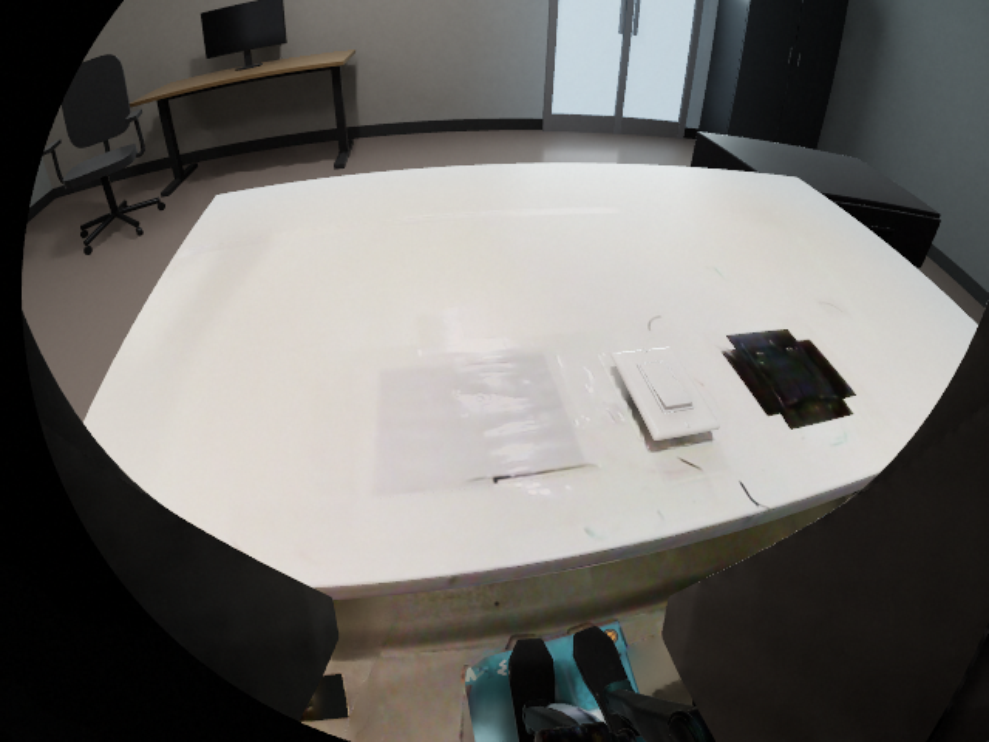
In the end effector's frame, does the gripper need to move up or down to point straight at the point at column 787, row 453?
Down
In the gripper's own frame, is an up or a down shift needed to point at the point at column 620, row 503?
Down
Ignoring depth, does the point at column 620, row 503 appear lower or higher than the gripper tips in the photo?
Higher
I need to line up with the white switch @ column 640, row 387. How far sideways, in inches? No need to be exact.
Right 5 in
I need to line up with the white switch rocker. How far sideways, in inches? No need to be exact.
Right 6 in
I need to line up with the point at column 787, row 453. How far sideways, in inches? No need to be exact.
Right 11 in
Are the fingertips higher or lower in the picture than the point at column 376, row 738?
Higher
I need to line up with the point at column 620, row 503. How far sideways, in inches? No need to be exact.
Right 4 in
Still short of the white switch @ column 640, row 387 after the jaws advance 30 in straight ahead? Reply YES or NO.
NO
